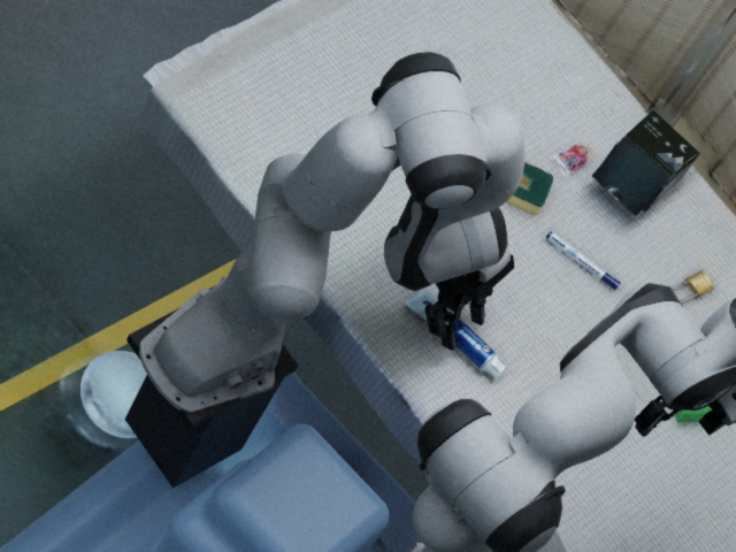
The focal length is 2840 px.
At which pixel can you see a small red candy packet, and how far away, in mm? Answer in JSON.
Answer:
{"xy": [574, 159], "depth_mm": 4665}

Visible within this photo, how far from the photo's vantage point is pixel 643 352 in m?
3.837

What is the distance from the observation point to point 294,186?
12.811 feet

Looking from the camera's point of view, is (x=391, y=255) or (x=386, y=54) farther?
(x=386, y=54)

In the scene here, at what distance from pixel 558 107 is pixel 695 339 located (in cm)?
97.5

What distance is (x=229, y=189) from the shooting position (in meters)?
4.468

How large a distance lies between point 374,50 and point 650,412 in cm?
95.0

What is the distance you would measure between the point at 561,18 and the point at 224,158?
690 mm

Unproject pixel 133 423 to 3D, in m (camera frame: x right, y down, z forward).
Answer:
(-0.377, 0.238, 4.580)

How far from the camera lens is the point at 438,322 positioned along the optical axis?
170.61 inches

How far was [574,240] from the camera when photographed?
181.35 inches

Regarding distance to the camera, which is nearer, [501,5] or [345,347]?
[345,347]

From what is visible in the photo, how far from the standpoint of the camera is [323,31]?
4.660 metres

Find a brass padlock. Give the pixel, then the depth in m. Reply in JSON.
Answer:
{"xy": [699, 281], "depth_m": 4.625}

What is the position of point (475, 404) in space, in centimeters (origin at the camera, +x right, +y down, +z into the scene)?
(13.7, 16.3, 361.3)

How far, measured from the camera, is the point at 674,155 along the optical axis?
4.620 metres

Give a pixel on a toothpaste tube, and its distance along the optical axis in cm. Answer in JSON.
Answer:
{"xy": [481, 359], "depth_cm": 441.4}

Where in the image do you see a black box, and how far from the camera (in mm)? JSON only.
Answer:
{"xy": [658, 165], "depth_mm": 4588}

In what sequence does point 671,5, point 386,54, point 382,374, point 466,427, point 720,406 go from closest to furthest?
point 466,427
point 720,406
point 382,374
point 386,54
point 671,5

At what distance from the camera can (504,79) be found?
4.718 meters

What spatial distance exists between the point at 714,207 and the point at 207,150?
86.6cm
